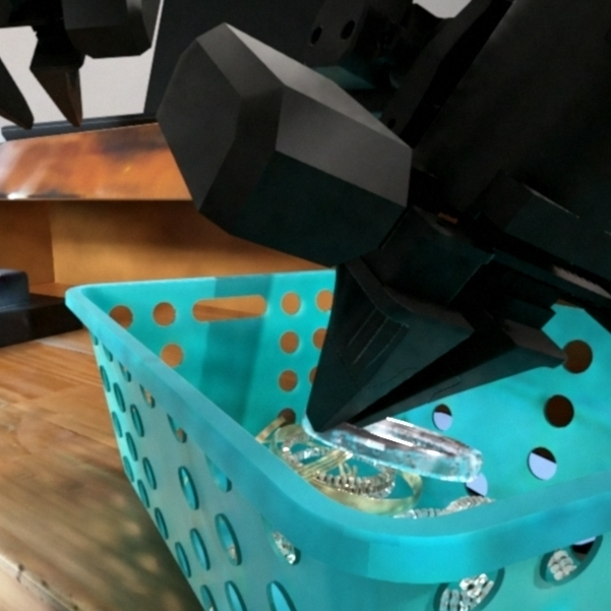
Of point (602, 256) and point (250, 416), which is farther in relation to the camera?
point (250, 416)

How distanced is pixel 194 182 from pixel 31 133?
48.3 cm

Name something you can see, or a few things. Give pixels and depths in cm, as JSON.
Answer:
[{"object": "clear glittery bangle", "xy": [445, 465], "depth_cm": 19.9}, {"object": "flat black box", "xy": [40, 313], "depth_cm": 66.4}]

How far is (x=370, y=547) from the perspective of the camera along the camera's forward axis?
0.292 feet

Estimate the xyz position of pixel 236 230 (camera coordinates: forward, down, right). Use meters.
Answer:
(0.114, -0.014, -0.014)

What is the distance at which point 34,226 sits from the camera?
108.4 cm

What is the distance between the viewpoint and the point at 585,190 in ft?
0.486

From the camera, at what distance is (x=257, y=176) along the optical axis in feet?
0.359

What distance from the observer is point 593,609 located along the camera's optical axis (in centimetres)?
13.9

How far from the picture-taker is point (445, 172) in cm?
15.8

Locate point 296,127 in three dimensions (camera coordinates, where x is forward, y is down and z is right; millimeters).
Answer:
(111, -32, -2)

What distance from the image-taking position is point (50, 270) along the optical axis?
1.122 meters

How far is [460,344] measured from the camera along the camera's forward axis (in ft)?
0.613

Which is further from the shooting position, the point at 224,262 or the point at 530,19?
the point at 224,262

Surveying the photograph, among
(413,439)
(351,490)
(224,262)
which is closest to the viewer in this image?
(413,439)

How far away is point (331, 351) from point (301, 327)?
205 millimetres

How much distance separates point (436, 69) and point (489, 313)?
0.070 m

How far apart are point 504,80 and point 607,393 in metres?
0.168
